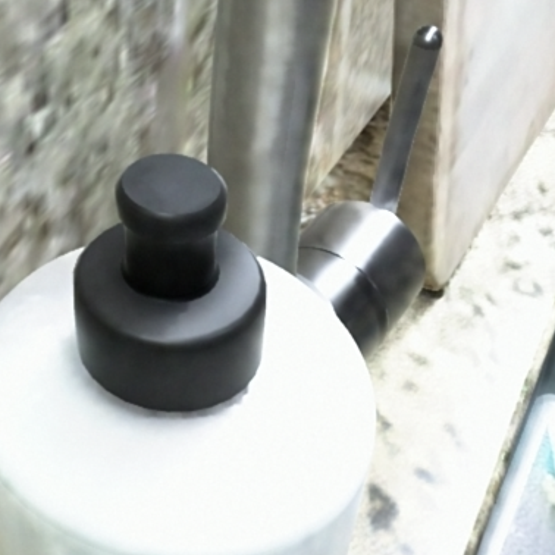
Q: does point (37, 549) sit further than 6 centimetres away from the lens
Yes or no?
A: yes
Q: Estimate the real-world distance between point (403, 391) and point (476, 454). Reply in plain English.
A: The distance separating point (403, 391) and point (476, 454) is roughly 3.6 centimetres.
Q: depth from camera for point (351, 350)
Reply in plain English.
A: The distance from the camera to point (351, 350) comes out to 17.0 centimetres.
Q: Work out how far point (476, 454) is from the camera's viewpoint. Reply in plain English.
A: Point (476, 454) lies at roughly 37.8 centimetres from the camera.
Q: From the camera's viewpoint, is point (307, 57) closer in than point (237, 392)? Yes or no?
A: no
